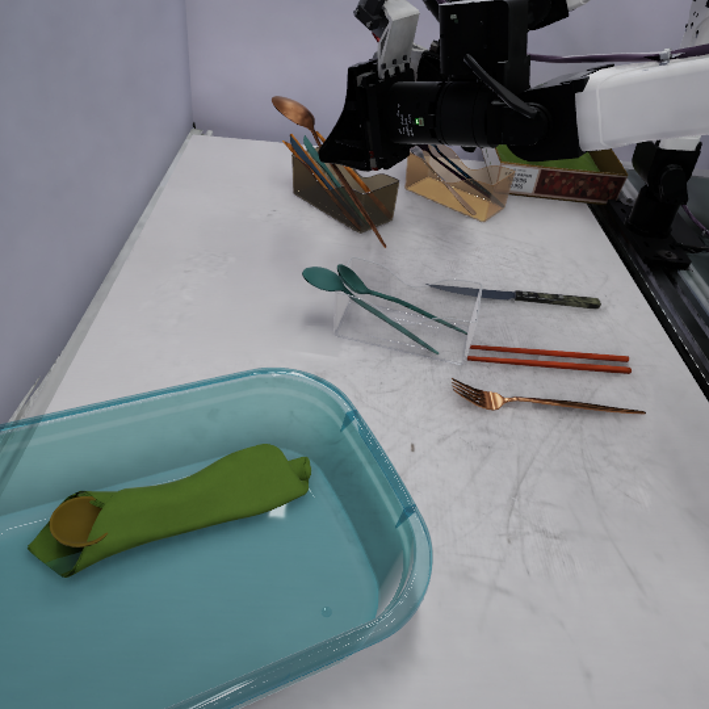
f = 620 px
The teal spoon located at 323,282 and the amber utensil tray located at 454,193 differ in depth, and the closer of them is the teal spoon.
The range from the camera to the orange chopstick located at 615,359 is 73.5 cm.
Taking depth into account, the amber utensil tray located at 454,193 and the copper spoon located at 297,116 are 37.7 cm apart.
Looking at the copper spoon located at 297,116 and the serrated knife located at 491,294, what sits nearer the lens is the copper spoon.
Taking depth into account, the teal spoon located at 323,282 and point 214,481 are 24.9 cm apart.
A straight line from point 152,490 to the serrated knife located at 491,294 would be 49.7 cm long.
